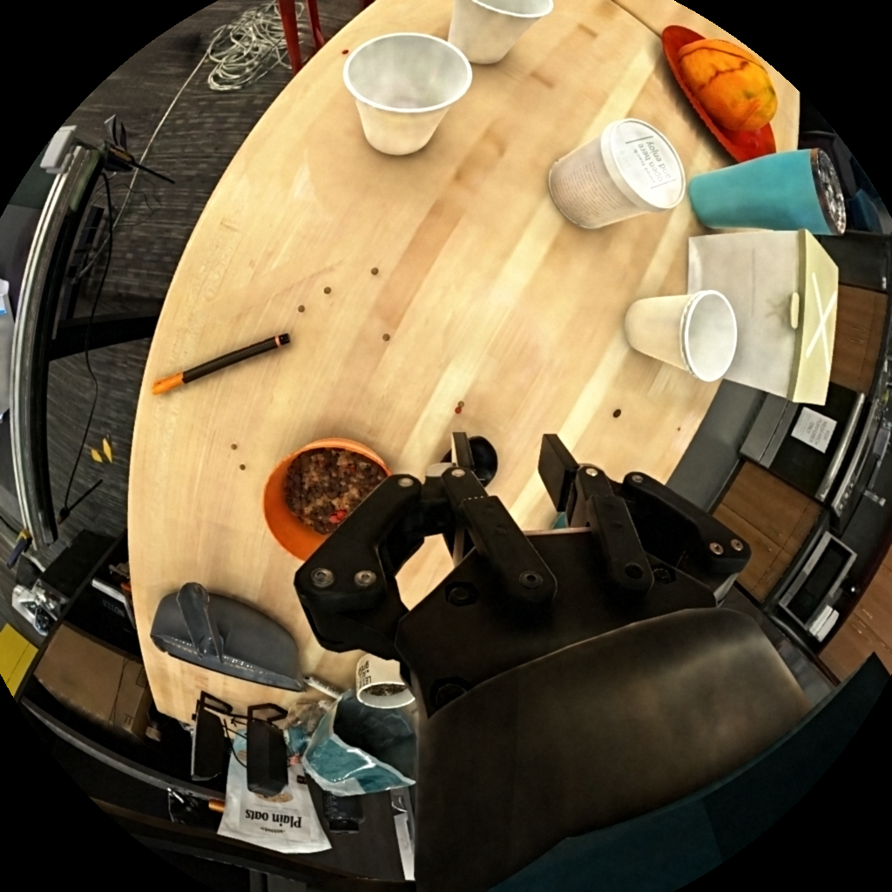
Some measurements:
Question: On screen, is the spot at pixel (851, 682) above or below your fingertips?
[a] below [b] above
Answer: a

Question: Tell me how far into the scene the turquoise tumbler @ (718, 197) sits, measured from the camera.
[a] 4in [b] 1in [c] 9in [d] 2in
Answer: c

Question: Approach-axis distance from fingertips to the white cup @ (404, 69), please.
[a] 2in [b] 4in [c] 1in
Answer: b

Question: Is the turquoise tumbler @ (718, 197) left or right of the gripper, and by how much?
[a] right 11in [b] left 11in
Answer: a

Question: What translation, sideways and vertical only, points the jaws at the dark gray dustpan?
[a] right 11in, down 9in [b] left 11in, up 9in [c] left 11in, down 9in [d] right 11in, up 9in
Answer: c

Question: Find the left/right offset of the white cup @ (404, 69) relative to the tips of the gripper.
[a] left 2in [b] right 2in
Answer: a

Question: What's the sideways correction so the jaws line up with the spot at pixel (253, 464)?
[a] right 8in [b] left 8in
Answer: b

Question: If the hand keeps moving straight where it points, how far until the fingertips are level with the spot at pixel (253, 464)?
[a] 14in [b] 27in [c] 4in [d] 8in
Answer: c

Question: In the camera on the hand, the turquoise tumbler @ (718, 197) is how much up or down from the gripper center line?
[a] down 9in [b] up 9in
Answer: b

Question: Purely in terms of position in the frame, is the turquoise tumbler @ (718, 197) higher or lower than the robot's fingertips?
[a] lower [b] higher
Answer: b

